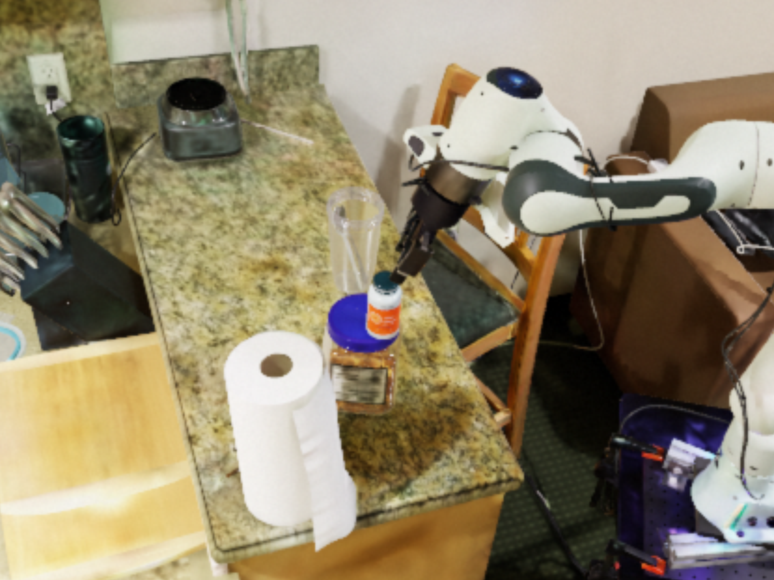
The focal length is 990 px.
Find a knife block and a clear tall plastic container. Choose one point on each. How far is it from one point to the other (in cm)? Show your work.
Knife block: at (60, 293), depth: about 171.0 cm
Clear tall plastic container: at (355, 234), depth: about 172.4 cm
Difference across the image: about 51.8 cm
Depth difference = 172.4 - 171.0 = 1.4 cm
Total distance = sqrt(difference across the image^2 + depth difference^2) = sqrt(51.8^2 + 1.4^2) = 51.8 cm
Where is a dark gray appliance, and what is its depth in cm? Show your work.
Position in the image: (207, 112)
Edges: (195, 76), (203, 160)
Size in the image = sqrt((203 - 195)^2 + (160 - 76)^2) = 84 px
Actual size: about 18.2 cm
Depth = focal length * actual size / size in the image = 990 * 18.2 / 84 = 214.5 cm
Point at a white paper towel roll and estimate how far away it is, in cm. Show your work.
Position in the image: (276, 409)
Edges: (237, 453), (339, 430)
Size in the image = sqrt((339 - 237)^2 + (453 - 430)^2) = 105 px
Actual size: about 14.6 cm
Depth = focal length * actual size / size in the image = 990 * 14.6 / 105 = 137.7 cm
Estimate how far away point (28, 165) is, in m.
2.174
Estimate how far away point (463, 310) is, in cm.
233.5
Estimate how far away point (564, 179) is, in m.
1.187
